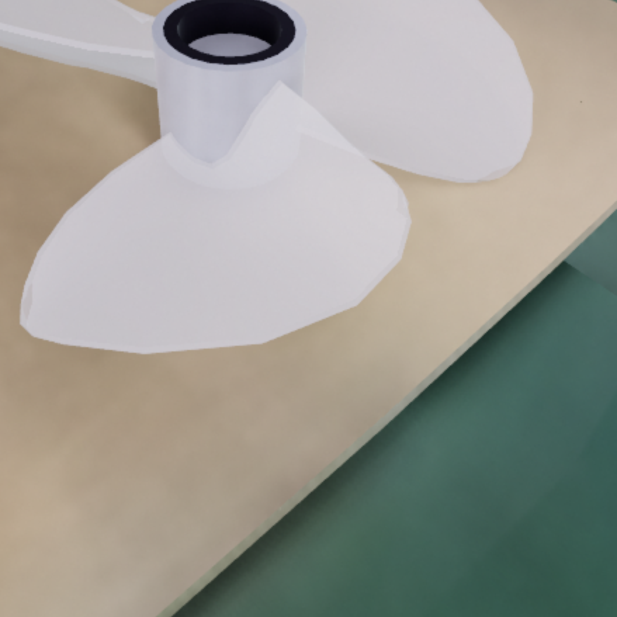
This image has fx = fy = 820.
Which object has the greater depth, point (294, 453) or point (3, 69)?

Point (3, 69).

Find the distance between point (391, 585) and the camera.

13 centimetres.

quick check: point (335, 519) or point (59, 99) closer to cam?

Point (335, 519).

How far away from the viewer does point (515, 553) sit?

13 centimetres.

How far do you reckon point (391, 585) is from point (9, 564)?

6 centimetres.

